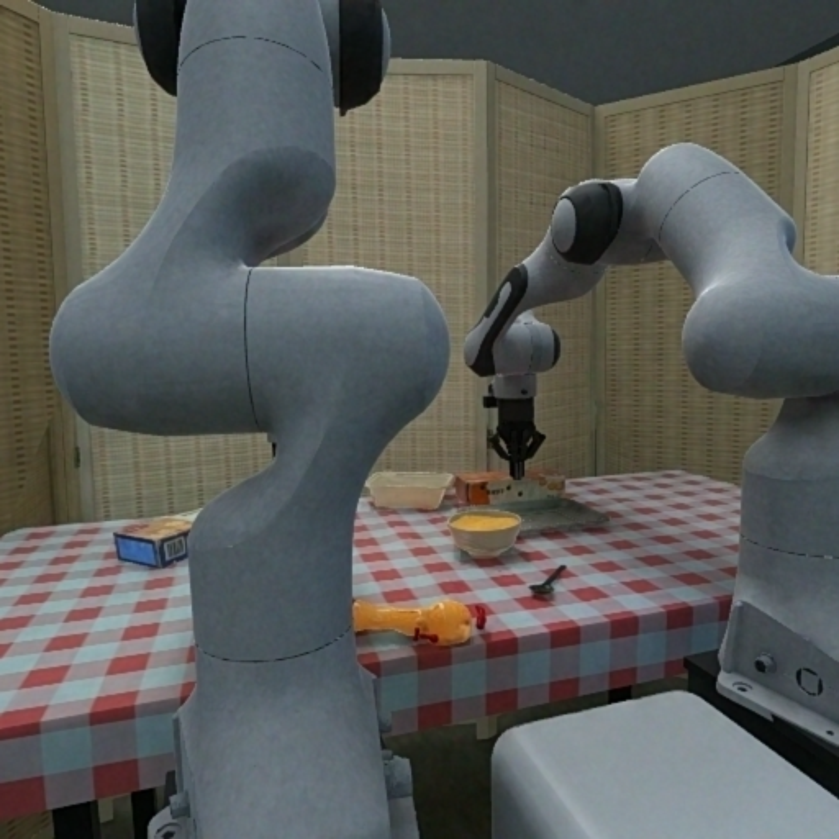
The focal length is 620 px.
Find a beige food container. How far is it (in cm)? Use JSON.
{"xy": [395, 497], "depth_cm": 128.2}
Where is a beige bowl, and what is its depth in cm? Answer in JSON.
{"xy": [477, 541], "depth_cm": 94.6}
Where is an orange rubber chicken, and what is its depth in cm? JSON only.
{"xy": [418, 625], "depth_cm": 68.9}
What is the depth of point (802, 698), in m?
0.543
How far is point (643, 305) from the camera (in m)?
1.777
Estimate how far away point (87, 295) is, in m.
0.371
